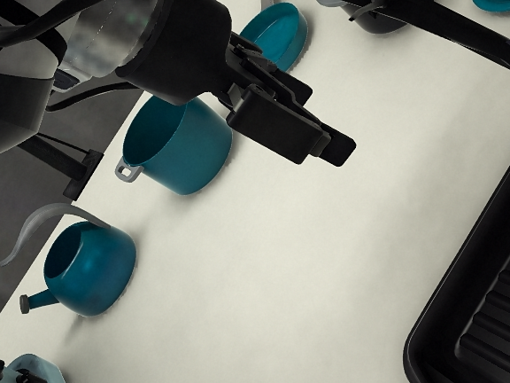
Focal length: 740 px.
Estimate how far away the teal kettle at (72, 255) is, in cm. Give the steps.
Real size: about 12.3 cm
Opposite edges: (46, 305), (93, 215)
Apparent size = sqrt((93 - 46)^2 + (305 - 215)^2) = 102 px
Depth = focal length * real size / apparent size = 740 * 12.3 / 102 = 89.2 cm
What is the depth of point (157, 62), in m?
0.46
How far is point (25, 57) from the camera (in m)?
0.32
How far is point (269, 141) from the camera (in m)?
0.47
